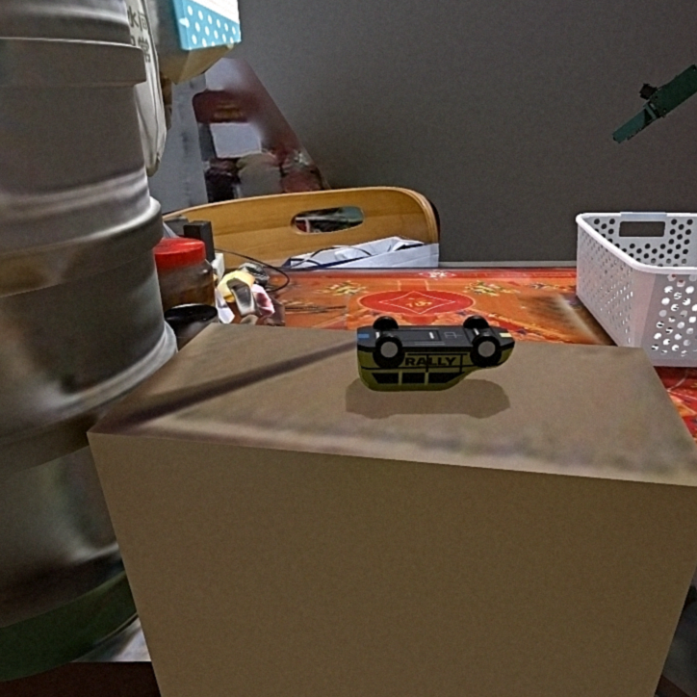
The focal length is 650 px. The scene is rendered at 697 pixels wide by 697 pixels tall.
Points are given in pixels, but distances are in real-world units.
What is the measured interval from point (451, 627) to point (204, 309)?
516mm

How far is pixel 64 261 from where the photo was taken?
30.6cm

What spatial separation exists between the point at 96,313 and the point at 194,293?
421 mm

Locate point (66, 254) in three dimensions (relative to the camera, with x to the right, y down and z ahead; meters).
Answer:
(-0.133, -0.044, 0.306)

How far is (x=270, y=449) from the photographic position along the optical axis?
0.23 m

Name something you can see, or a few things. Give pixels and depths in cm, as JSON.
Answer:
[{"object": "toy car", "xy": [422, 349], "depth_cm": 26.7}, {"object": "white perforated plastic basket", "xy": [648, 307], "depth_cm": 74.5}]

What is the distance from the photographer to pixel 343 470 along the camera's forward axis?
0.23 meters

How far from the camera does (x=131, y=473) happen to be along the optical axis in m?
0.25

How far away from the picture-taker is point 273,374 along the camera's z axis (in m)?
0.29

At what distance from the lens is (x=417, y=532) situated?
23.8 cm

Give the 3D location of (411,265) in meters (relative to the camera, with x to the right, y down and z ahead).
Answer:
(0.121, -0.161, 1.252)

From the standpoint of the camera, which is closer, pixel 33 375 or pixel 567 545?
pixel 567 545

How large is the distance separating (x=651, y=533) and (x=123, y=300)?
27.7 centimetres

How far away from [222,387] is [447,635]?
5.33 inches

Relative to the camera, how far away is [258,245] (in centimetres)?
142.2

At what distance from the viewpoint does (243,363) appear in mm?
306

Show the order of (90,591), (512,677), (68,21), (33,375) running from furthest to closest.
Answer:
(90,591), (33,375), (68,21), (512,677)

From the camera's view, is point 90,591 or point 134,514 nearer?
point 134,514
